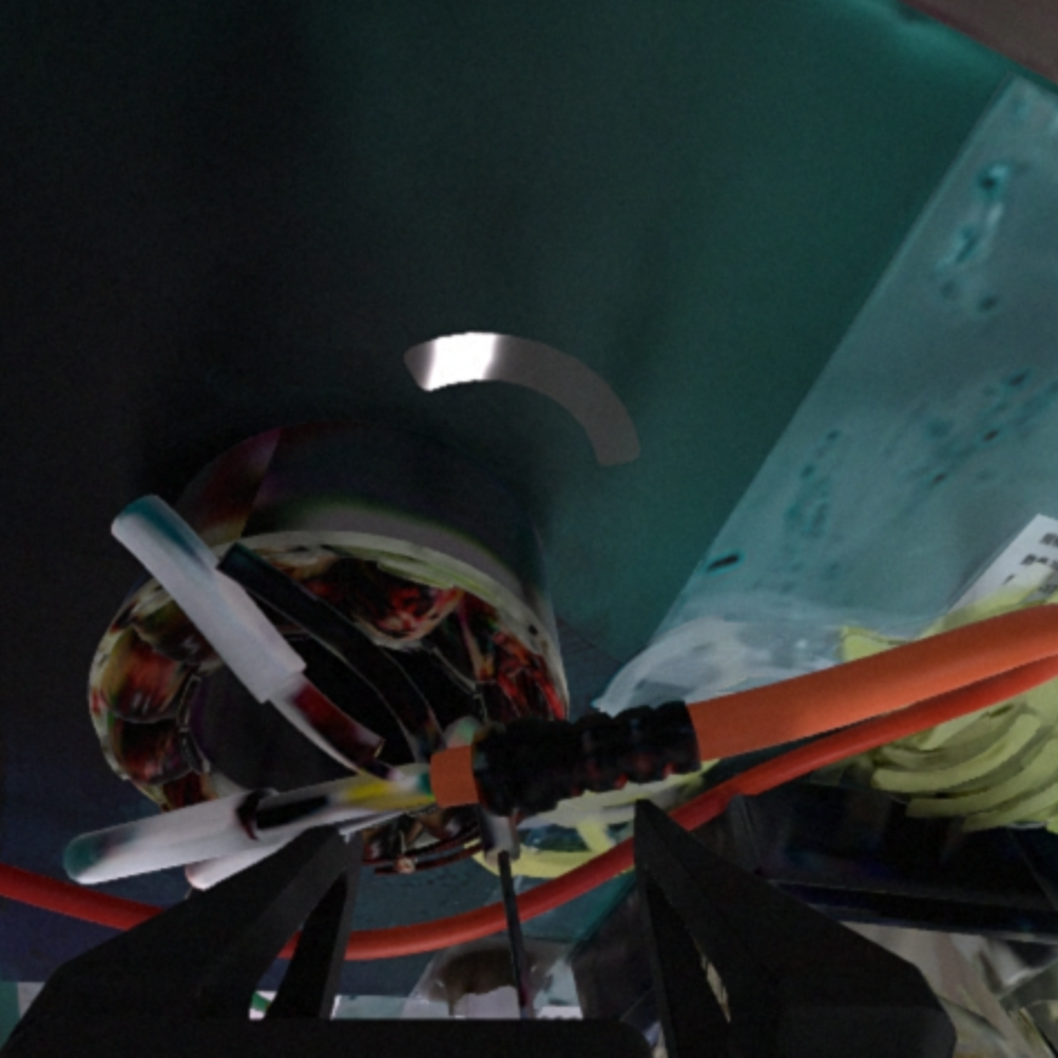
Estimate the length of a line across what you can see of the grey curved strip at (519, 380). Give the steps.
Actual span ≈ 6.5 cm
Endpoints: (427, 341), (635, 430)
Span in pixels = √((635 - 427)² + (430 - 341)²) = 226 px
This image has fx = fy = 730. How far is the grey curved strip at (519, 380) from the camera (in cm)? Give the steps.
Distance from the camera = focal length × actual span / span in pixels = 730 × 6.5 / 226 = 21.0 cm
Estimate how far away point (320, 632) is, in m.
0.14
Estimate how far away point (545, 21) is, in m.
0.16
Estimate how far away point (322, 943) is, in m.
0.14
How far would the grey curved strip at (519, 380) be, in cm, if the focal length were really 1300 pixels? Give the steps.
Distance from the camera = focal length × actual span / span in pixels = 1300 × 6.5 / 226 = 37.4 cm
